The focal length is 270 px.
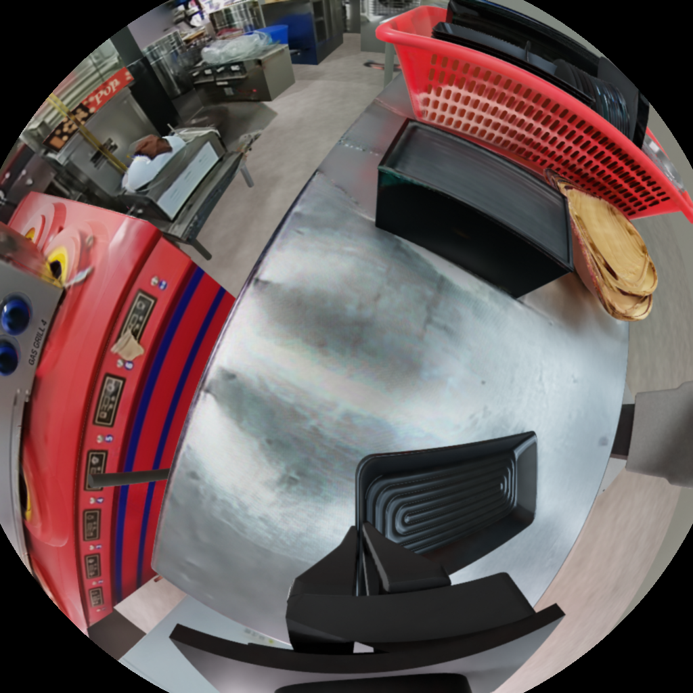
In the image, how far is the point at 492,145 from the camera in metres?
0.276

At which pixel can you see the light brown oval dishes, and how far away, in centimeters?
(603, 228), 22.9 centimeters

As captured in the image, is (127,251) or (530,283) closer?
(530,283)

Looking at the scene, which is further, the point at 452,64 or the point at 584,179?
the point at 584,179

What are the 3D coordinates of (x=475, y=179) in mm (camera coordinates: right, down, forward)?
(112, -144, 182)

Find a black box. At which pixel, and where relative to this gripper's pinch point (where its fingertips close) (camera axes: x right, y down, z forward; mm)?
(500, 196), offset (125, -234, 51)

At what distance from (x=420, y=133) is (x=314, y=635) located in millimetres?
334

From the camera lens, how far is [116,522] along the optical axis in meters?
0.484

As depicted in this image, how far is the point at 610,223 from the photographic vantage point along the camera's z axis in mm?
223

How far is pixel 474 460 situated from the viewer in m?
0.190

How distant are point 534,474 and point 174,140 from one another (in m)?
1.438

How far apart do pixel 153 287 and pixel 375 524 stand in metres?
0.619

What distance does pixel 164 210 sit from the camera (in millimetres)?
847

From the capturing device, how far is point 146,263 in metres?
0.441

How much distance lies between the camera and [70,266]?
29.2cm

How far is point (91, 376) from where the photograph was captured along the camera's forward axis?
346mm

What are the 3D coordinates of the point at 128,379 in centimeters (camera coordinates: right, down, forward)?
(-51.7, 7.8, 48.8)

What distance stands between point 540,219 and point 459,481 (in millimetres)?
232

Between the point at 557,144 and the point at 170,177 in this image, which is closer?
the point at 557,144
